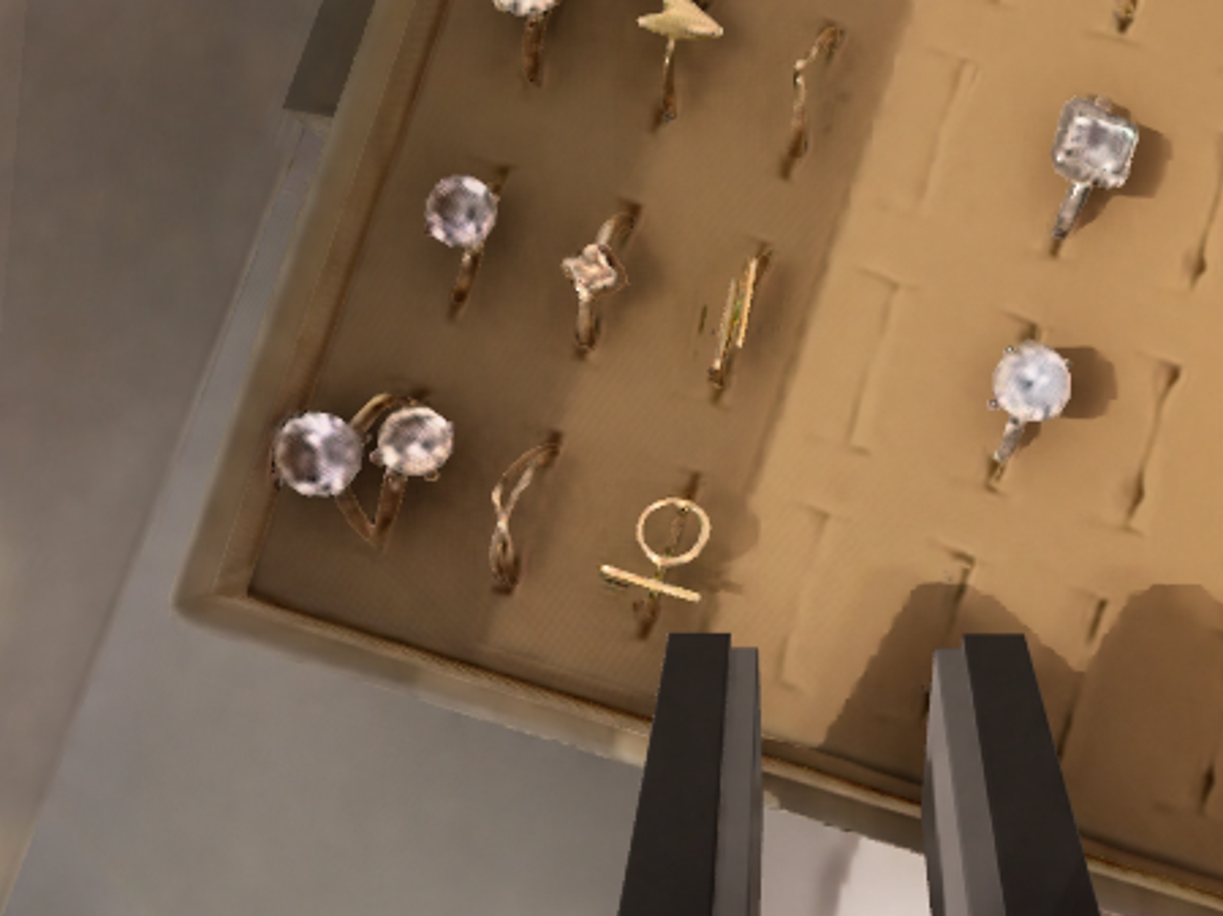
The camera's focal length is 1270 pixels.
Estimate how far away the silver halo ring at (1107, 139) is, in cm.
17.6
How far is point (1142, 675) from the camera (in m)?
0.173
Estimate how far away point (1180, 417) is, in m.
0.177
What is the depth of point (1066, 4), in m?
0.184
